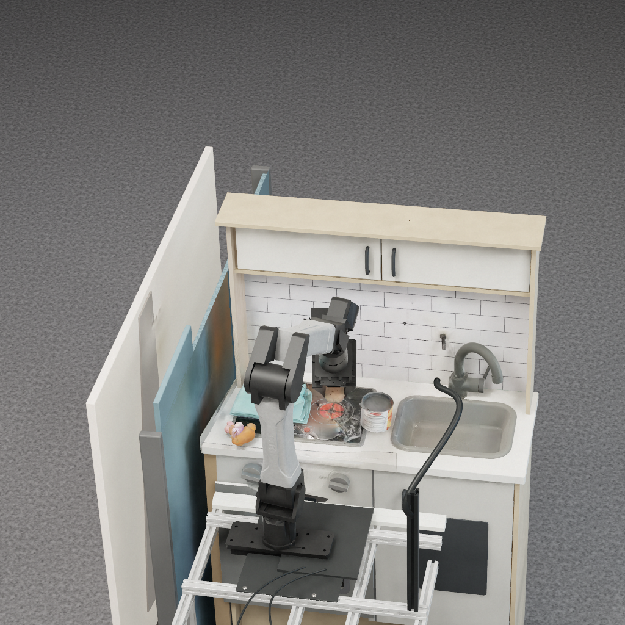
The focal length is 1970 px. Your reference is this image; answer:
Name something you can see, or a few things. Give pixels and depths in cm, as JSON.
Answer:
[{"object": "can", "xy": [373, 418], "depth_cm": 398.0}, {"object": "orange toy", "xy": [240, 435], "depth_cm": 395.8}, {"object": "tap spout", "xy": [474, 348], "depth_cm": 397.7}]

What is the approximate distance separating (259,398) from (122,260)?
226.5cm

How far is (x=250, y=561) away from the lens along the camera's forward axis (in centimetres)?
371.7

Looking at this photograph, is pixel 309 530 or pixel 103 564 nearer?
pixel 309 530

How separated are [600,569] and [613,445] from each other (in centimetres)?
46.8

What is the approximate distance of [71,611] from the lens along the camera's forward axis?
452.5 cm

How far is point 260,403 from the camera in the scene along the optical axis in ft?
11.630

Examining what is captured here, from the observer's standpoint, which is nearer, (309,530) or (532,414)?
(309,530)

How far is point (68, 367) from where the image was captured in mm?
5309

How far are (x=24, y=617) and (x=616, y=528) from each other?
1413 millimetres

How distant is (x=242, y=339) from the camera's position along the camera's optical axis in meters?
4.106

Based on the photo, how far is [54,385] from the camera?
524.3 cm

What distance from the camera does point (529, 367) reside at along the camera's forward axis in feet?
13.022

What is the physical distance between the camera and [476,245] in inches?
149.09

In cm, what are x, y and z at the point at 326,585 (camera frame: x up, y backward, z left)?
(-50.6, -365.6, -2.5)

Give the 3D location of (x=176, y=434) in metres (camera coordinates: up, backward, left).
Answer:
(-0.244, -3.939, 0.272)

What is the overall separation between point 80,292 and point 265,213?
1809 millimetres

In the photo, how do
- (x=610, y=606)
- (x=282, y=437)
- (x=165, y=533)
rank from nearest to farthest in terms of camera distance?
(x=282, y=437)
(x=165, y=533)
(x=610, y=606)
